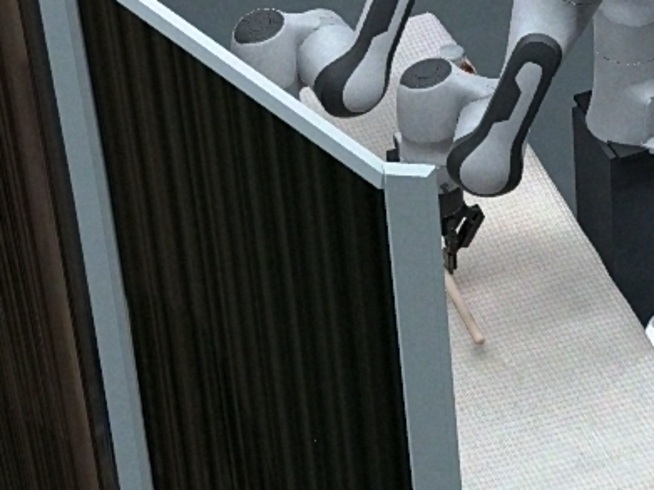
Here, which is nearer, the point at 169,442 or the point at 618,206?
the point at 169,442

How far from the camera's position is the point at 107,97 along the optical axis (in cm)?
332.2

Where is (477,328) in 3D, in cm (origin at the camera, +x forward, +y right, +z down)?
(407.8, 20.4, 11.3)

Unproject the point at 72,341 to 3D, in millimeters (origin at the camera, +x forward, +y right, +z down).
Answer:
(4190, -354, 135)

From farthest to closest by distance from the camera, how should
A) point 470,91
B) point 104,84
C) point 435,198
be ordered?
1. point 470,91
2. point 104,84
3. point 435,198

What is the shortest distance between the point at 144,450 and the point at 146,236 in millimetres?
352

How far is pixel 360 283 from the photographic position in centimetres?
303.0

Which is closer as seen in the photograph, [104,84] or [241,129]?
[241,129]

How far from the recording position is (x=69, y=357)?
4212mm

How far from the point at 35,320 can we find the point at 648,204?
0.94 m

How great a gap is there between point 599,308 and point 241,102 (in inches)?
47.28

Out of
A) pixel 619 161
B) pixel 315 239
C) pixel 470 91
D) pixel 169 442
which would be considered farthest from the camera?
pixel 619 161

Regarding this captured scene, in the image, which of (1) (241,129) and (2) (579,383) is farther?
(2) (579,383)

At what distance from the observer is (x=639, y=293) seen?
459.0cm

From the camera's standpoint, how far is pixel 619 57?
14.234 ft

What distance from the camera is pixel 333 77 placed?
4018 millimetres

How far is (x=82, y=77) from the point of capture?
3.31 meters

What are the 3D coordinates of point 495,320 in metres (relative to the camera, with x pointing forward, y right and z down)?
(4.150, 0.233, 0.104)

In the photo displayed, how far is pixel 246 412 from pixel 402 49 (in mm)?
1338

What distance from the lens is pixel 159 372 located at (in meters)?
3.56

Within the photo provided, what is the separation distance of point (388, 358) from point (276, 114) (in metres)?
0.29

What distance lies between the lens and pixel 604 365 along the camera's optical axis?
405.7 centimetres
